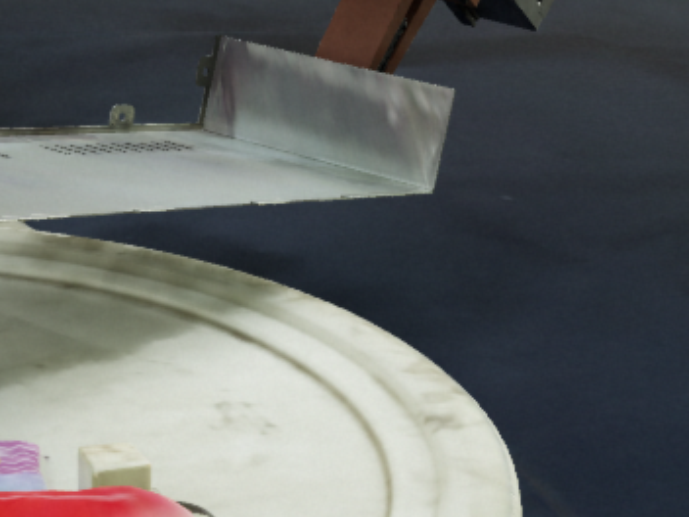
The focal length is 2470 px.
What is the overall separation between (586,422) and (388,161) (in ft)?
0.427

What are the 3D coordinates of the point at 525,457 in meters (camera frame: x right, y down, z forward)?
(0.061, 0.067, 0.841)

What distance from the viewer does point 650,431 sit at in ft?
2.838

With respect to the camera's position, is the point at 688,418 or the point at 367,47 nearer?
the point at 688,418

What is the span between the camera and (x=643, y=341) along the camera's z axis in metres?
0.947

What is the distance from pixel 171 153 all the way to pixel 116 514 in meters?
0.421

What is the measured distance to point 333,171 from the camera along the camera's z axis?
0.933 metres

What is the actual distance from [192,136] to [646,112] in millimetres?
351

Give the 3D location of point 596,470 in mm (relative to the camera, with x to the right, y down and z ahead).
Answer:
(84, 71, 832)

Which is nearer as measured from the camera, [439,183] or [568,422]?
[568,422]

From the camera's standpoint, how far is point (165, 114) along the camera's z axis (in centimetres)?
123.1

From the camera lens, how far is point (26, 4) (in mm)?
1444

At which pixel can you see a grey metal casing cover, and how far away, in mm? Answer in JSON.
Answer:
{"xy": [308, 118], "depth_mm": 957}

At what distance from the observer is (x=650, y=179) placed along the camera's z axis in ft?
3.758

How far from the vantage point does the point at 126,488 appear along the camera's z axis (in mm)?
524

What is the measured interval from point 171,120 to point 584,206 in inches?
9.02

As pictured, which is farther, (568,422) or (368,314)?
(368,314)

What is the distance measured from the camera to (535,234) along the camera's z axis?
1.066 m
